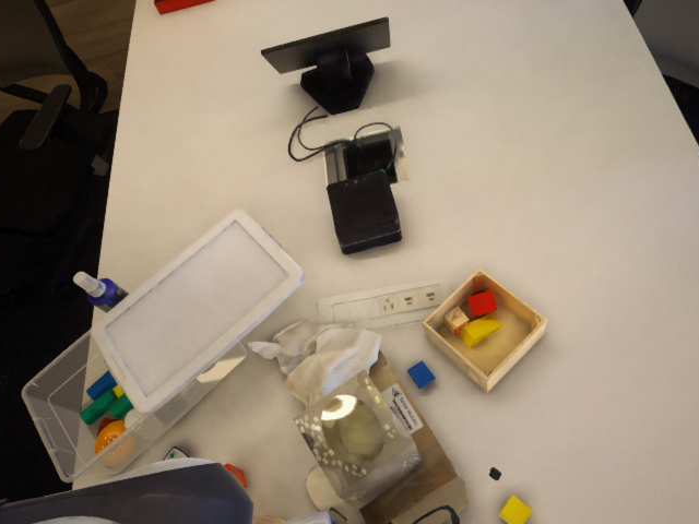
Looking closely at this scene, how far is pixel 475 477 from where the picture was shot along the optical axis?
0.772 m

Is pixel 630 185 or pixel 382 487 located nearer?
pixel 382 487

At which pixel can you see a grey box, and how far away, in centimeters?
[341, 435], 65.6 centimeters

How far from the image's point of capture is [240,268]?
35.08 inches

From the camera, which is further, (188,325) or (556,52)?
(556,52)

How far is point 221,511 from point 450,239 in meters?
0.717

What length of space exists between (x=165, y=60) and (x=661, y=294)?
4.152ft

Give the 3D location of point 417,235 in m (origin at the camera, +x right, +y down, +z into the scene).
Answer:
(0.125, -0.049, 0.986)

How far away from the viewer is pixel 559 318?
85.8 cm

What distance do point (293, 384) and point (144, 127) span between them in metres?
0.804

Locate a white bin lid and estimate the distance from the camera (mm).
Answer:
[228,288], 877 mm

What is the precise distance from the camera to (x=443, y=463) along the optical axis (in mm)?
742

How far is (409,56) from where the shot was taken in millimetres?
1217

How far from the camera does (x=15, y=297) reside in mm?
2048

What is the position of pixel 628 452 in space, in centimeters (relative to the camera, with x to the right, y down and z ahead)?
(38.6, 26.4, 74.8)

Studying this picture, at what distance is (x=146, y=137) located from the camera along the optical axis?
127.7cm

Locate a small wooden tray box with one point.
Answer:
(521, 317)

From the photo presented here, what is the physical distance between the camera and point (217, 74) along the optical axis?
4.368 ft

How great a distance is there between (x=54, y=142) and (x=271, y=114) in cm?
97.0

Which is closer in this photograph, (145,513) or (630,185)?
(145,513)
